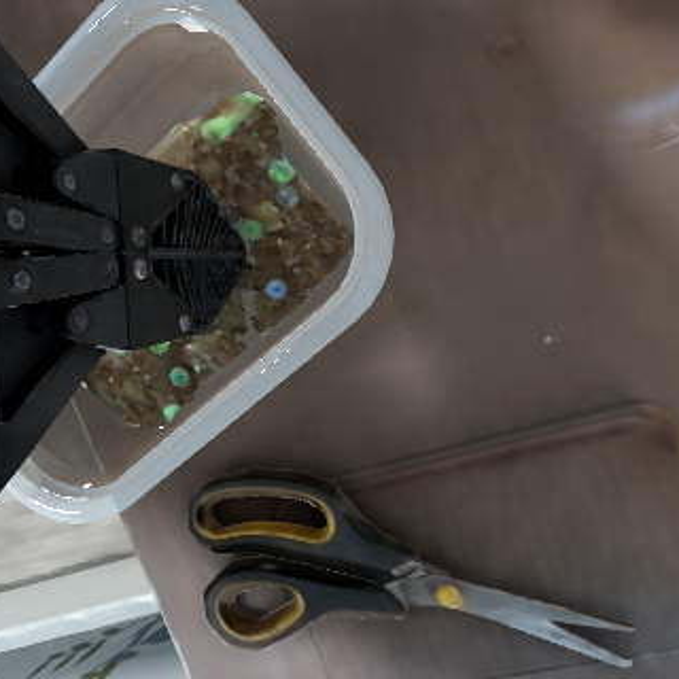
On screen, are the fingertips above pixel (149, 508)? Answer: Yes.
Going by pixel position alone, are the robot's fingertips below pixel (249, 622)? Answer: No.
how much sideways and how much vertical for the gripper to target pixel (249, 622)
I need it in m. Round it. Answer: Translate 0.00 meters right and 0.15 meters down.
